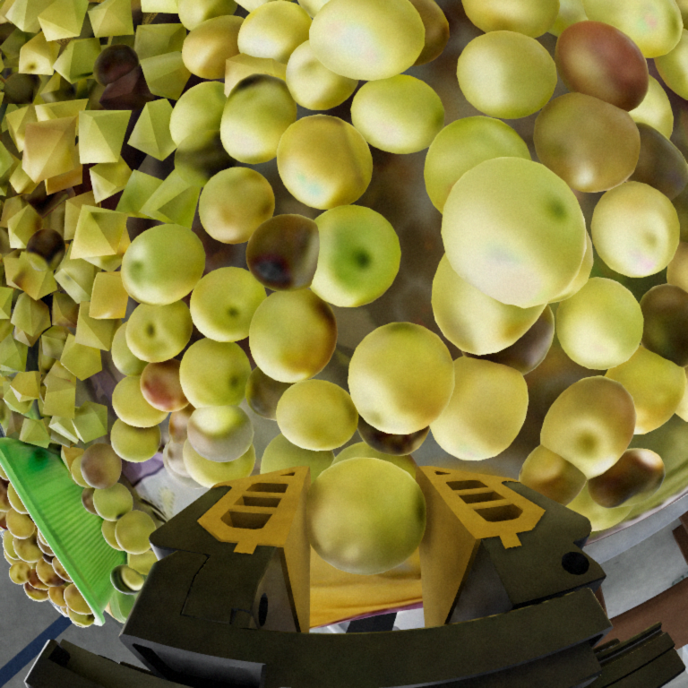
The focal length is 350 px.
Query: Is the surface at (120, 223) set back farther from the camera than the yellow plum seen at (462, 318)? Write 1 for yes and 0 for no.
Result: 1
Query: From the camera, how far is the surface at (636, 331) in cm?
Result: 9.0
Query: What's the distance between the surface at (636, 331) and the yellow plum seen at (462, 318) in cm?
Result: 7.0
